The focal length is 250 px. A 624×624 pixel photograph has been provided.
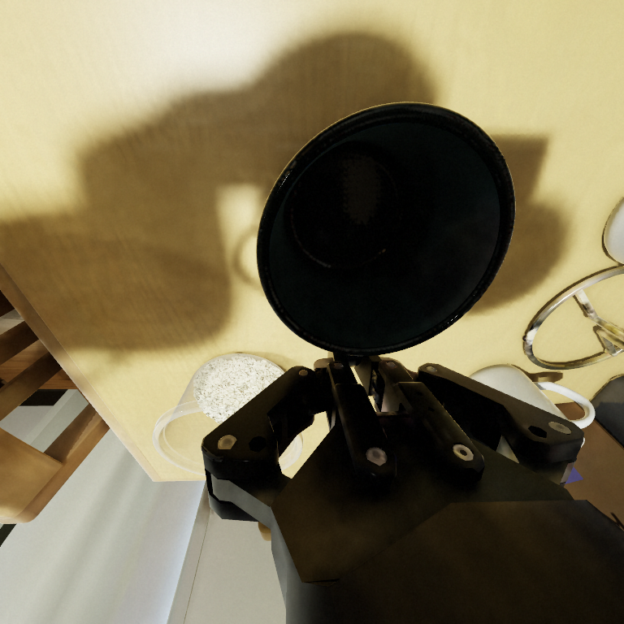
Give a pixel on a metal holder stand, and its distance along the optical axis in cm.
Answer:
(573,291), 22.9 cm

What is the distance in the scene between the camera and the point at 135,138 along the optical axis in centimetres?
15.9

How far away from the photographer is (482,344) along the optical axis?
0.278 meters

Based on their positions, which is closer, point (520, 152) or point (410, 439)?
point (410, 439)

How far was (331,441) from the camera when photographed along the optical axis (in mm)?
85

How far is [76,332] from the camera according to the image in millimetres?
249

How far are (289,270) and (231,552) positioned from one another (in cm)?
126.1

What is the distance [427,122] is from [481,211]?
47mm

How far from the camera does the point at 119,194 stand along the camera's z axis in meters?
0.178

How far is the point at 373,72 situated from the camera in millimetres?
145

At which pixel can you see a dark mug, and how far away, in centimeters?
(405, 244), 17.3 centimeters

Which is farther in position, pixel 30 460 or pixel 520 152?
pixel 30 460

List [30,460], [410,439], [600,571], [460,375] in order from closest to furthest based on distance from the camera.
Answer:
[600,571], [410,439], [460,375], [30,460]

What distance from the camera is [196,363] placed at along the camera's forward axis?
28.1 centimetres

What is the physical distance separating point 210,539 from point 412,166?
1349 millimetres

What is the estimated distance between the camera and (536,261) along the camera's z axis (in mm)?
220

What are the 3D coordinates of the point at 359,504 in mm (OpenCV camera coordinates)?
(12, 49, 64)

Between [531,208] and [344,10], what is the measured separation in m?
0.181

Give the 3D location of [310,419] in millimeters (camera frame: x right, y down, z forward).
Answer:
(-1, 52, 122)
